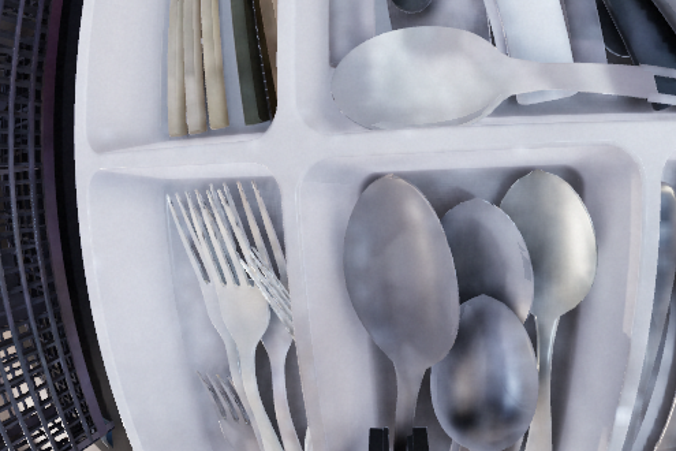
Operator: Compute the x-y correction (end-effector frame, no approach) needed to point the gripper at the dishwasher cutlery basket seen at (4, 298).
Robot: Left: 199 mm, up: 35 mm.
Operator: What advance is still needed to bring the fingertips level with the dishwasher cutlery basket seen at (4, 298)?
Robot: 9 mm.
